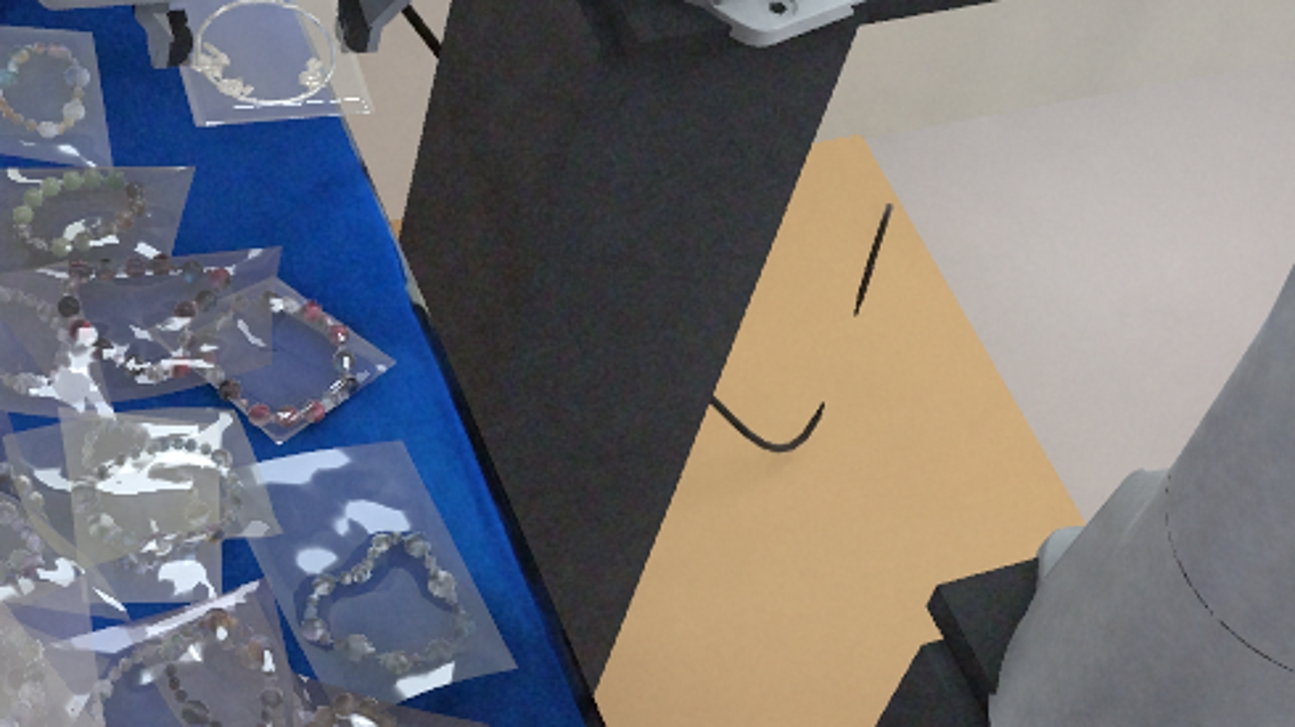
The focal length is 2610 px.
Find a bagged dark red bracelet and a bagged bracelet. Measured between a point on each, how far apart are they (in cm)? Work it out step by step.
Bagged dark red bracelet: pixel (104, 347), depth ≈ 99.0 cm
Bagged bracelet: pixel (408, 625), depth ≈ 95.4 cm
Gap across the image ≈ 15.4 cm
Depth gap = 99.0 − 95.4 = 3.6 cm
Distance = √(gap across the image² + depth gap²) = √(15.4² + 3.6²) = 15.8 cm
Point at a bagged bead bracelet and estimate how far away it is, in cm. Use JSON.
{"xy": [114, 495], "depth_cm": 95.3}
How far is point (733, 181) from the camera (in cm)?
130.2
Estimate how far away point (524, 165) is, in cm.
128.2
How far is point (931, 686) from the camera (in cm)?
100.0
